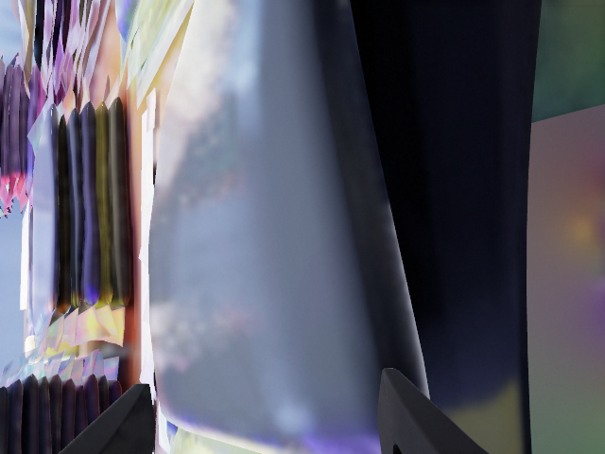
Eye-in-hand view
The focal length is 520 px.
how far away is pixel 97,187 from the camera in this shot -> approx. 61.2 centimetres
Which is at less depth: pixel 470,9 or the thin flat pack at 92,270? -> pixel 470,9
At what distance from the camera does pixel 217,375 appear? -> approx. 21.5 centimetres
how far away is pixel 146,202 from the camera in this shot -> approx. 51.7 centimetres
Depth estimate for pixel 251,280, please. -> approx. 16.4 centimetres
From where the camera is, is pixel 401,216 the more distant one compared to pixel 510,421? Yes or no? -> yes
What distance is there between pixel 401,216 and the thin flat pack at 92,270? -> approx. 47.0 centimetres
